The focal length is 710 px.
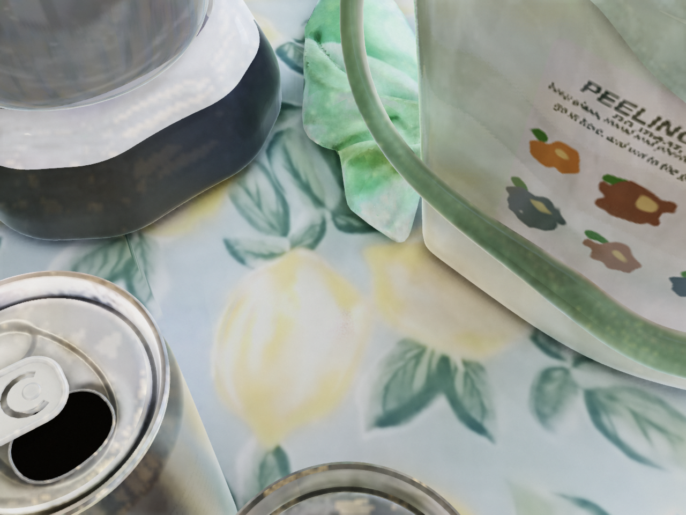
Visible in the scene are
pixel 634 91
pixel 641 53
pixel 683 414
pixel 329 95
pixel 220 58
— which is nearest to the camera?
pixel 641 53

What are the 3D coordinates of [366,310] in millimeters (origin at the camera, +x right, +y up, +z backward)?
(11, -25, -329)

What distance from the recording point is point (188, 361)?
1.025 feet

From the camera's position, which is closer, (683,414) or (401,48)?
(683,414)

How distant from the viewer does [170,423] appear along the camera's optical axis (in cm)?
14.7

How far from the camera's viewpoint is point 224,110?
1.101 ft

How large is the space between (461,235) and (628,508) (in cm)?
12.9

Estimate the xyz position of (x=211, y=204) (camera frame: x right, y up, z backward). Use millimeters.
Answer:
(-67, 27, -359)

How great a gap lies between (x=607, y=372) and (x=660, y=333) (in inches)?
3.89

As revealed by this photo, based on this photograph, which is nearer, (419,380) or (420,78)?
(420,78)

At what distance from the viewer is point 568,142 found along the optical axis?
220 mm

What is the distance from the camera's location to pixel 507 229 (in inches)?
9.57

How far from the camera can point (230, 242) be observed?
1.137ft

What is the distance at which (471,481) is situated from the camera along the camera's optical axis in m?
0.288

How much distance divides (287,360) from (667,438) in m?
0.166

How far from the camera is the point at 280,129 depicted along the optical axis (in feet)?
1.270

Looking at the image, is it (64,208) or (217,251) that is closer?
(64,208)

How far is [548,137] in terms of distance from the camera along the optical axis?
22.5 cm

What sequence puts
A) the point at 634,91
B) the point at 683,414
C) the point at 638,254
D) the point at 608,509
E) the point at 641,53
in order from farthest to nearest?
the point at 683,414 > the point at 608,509 > the point at 638,254 > the point at 634,91 > the point at 641,53

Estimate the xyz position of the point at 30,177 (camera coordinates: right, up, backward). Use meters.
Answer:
(-0.137, 0.035, -0.310)

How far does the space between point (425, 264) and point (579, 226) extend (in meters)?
0.106

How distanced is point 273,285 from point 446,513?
214mm

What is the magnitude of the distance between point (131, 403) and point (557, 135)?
0.151m
